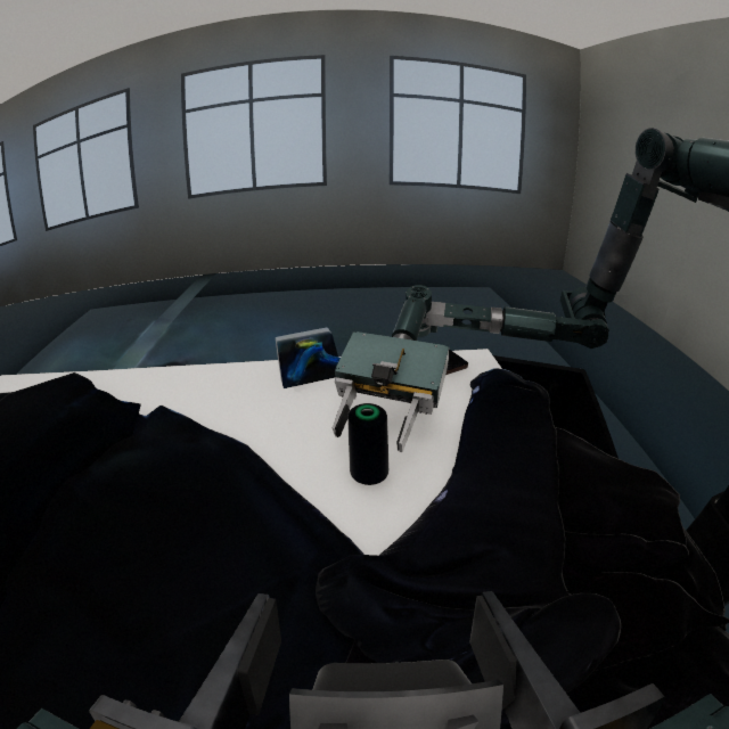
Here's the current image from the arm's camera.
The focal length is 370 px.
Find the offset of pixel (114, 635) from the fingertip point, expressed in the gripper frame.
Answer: 271 mm to the left, then 190 mm down, then 145 mm forward.
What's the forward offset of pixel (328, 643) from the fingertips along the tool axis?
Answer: ~182 mm.
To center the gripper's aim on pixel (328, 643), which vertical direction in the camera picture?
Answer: Down.
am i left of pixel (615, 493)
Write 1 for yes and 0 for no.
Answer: 1
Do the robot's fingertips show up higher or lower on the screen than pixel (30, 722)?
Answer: Higher.
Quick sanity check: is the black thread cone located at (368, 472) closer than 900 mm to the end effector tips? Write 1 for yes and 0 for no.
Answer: 1
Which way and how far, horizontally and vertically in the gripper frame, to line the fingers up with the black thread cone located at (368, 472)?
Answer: 1 mm to the right, then 40 mm down.
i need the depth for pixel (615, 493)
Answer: ~368 mm.
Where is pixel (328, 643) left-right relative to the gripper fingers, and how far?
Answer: 40 mm to the left.
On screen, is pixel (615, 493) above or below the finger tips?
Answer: Above.
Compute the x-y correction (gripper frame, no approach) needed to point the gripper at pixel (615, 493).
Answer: 306 mm to the right, then 60 mm down.
